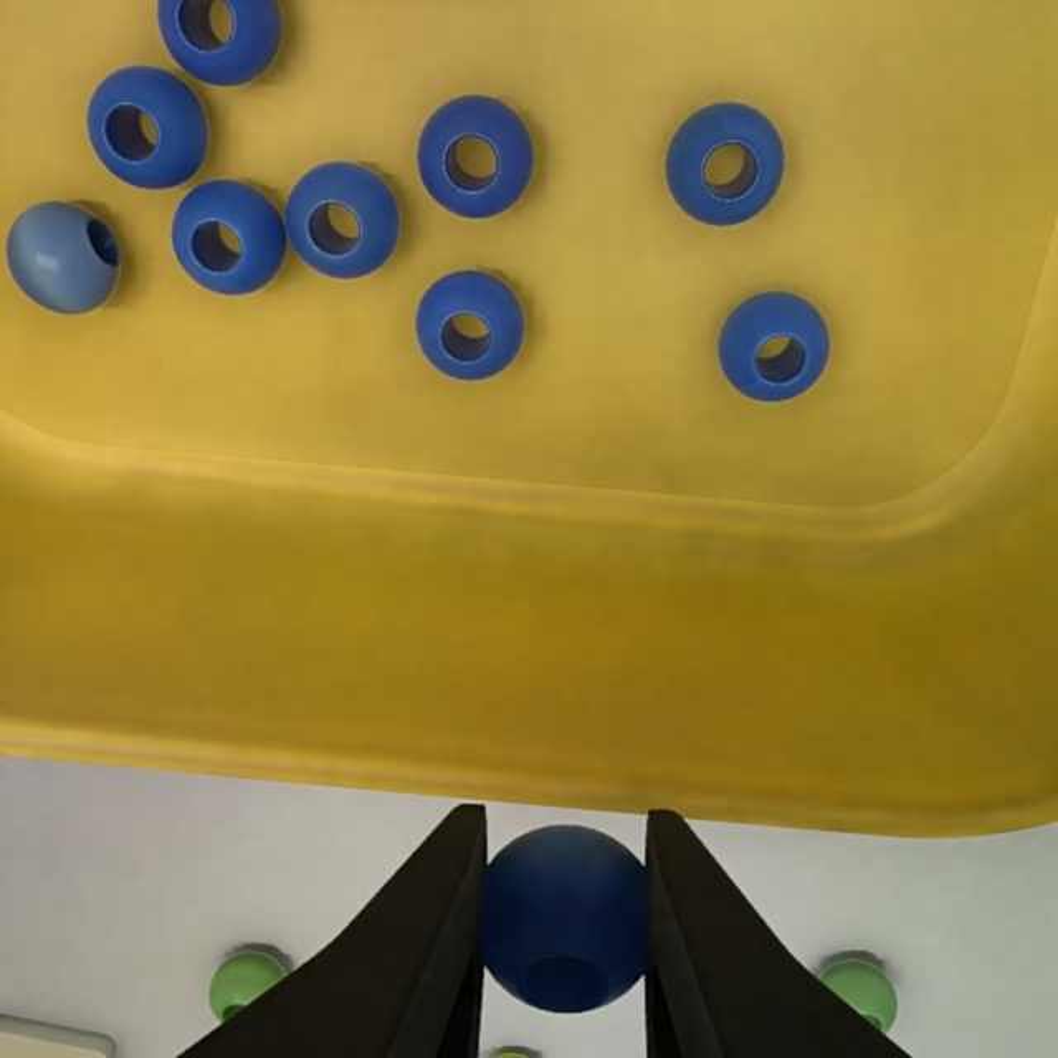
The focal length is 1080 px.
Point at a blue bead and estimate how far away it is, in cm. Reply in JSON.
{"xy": [204, 232], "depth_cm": 18.1}
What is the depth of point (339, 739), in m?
0.16
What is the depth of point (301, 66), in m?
0.18
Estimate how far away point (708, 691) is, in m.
0.17
